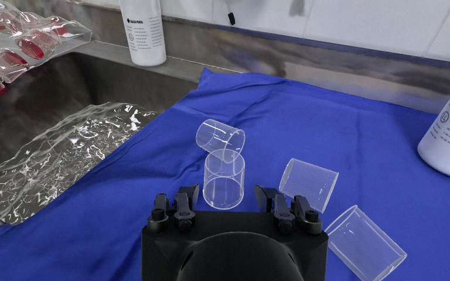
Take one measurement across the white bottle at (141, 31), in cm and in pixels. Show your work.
Physical size ~ 8.5 cm
Endpoints: (126, 34), (162, 29)
Apparent size = sqrt((162 - 126)**2 + (34 - 29)**2) = 36 px
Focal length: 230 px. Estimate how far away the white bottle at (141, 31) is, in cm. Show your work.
Depth = focal length * physical size / apparent size = 230 * 8.5 / 36 = 54.3 cm
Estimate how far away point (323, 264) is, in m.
0.111
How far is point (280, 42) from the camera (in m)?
0.488
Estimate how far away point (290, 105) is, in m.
0.454
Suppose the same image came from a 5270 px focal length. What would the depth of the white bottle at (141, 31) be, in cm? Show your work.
Depth = focal length * physical size / apparent size = 5270 * 8.5 / 36 = 1244.3 cm
